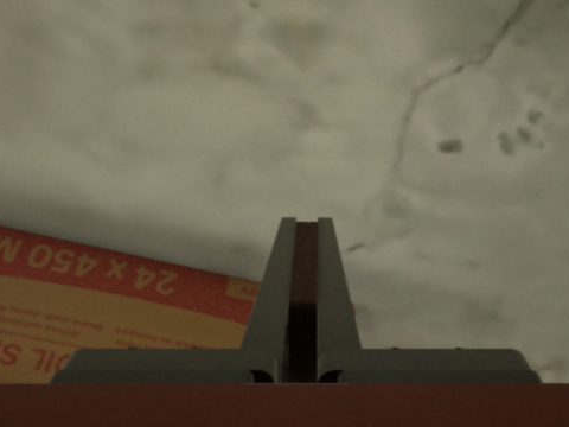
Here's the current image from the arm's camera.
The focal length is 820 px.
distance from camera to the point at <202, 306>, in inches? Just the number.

24.0

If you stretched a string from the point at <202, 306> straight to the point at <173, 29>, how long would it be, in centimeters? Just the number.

20.6

